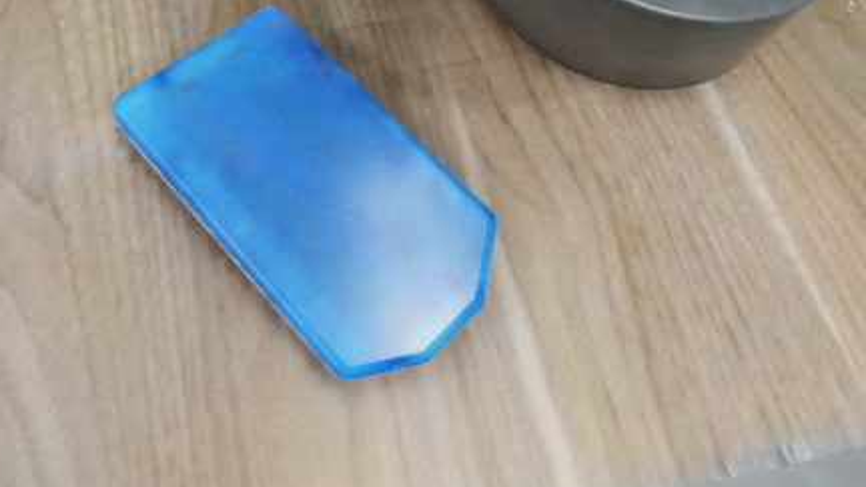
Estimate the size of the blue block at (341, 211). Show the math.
True span ≈ 13.2 cm
Opposite edges: (198, 47), (451, 338)
Span in the image = √((451 − 198)² + (338 − 47)²) = 386 px
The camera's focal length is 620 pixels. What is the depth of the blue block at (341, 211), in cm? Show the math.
Depth = focal length × true span ÷ span in the image = 620 × 13.2 ÷ 386 = 21.2 cm
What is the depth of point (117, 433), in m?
0.19
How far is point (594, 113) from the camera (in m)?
0.25
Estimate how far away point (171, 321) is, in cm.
20.7
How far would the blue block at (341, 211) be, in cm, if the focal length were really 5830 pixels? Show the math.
Depth = focal length × true span ÷ span in the image = 5830 × 13.2 ÷ 386 = 199.4 cm
